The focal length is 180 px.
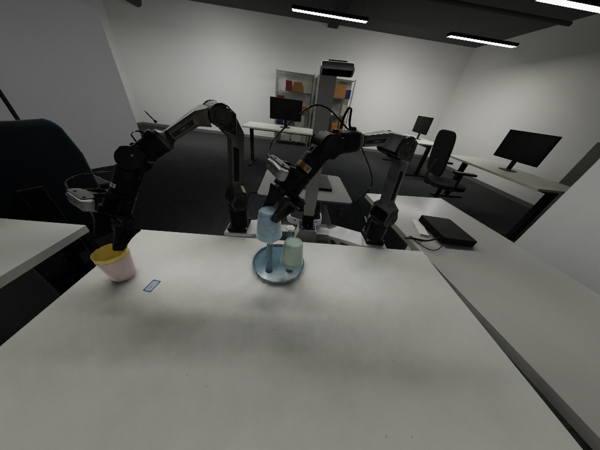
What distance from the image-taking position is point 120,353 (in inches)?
15.60

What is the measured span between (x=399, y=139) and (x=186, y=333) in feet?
2.424

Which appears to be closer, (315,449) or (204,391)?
(315,449)

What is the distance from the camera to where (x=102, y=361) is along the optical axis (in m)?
0.381

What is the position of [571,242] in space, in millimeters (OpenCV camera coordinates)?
(1268, 83, 856)

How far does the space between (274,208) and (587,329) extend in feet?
3.476

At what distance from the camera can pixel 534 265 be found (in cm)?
83.8

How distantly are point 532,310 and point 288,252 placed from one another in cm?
85.1

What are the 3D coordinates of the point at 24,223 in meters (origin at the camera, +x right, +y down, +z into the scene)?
(-1.013, -0.005, 0.675)

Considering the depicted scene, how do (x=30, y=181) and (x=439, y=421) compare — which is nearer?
(x=439, y=421)

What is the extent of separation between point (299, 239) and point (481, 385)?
1.796 ft

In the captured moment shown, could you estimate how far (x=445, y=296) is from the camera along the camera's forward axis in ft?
2.031

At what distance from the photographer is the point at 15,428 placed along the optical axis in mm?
300

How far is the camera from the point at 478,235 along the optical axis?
3.303 ft

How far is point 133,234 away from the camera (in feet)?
1.564

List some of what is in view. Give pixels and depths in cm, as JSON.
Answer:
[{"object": "flat black box", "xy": [444, 231], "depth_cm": 90.1}, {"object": "blue cup", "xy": [263, 233], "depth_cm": 49.2}, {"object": "pink cup", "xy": [126, 270], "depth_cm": 52.3}, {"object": "yellow cup", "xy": [108, 256], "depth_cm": 52.6}]

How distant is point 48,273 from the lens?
1329mm

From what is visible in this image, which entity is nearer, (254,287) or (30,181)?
(254,287)
